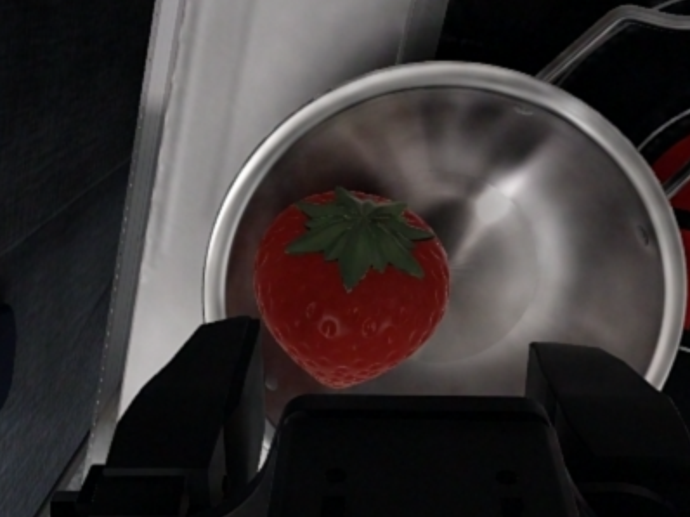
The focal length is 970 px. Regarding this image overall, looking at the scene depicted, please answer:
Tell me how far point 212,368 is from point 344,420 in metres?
0.06

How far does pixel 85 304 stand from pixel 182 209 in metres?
0.33

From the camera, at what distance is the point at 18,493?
47.6 cm

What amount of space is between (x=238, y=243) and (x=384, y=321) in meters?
0.04

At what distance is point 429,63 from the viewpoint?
18.3cm

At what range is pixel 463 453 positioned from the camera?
0.306 feet

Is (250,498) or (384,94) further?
(384,94)

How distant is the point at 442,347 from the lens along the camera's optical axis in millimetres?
229

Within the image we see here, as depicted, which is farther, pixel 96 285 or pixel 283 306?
pixel 96 285

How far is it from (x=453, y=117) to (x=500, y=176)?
0.75 inches

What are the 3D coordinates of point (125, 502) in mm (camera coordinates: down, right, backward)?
(31, -28, -122)

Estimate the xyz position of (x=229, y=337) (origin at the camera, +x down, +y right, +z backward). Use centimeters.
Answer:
(1.3, -1.9, -16.0)

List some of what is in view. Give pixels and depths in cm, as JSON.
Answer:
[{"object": "red toy food", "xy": [373, 269], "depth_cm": 18.8}]

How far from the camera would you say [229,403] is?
0.455 ft

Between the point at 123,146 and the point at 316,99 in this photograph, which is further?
the point at 123,146

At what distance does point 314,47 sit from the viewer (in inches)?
8.51

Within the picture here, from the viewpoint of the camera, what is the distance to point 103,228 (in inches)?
21.16

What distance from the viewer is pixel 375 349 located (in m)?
0.19
